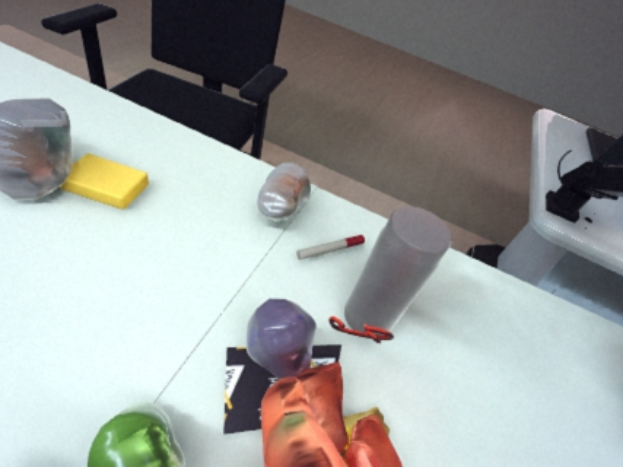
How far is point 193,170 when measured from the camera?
2.139 ft

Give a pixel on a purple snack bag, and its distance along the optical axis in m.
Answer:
(275, 349), 0.355 m

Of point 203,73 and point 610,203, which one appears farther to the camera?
point 203,73

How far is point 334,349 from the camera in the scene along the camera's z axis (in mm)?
467

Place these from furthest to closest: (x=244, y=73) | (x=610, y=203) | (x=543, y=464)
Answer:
1. (x=244, y=73)
2. (x=610, y=203)
3. (x=543, y=464)

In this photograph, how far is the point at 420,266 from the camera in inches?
15.06

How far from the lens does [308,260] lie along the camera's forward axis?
56.4cm

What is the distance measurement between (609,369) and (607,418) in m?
0.088

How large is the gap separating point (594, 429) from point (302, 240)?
46.8cm

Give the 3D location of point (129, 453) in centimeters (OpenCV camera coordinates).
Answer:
(-12.4, 14.9, 25.5)

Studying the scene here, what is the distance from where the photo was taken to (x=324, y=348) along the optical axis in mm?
465

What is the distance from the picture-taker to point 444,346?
1.669ft

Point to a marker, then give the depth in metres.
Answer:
(321, 250), 0.566 metres

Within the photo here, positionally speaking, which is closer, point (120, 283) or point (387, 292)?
point (387, 292)

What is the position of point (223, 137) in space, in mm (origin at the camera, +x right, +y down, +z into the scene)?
(-278, -304, 1182)

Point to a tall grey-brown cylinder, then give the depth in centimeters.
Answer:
(397, 250), 38.1 centimeters

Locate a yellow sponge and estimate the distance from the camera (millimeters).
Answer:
(82, 178), 544 millimeters

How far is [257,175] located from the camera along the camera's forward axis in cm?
68.1

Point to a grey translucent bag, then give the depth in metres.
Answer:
(38, 161), 0.491 metres

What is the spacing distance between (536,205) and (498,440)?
61.4cm

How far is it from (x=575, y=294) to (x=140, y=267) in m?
1.091

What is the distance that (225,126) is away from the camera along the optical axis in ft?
4.038
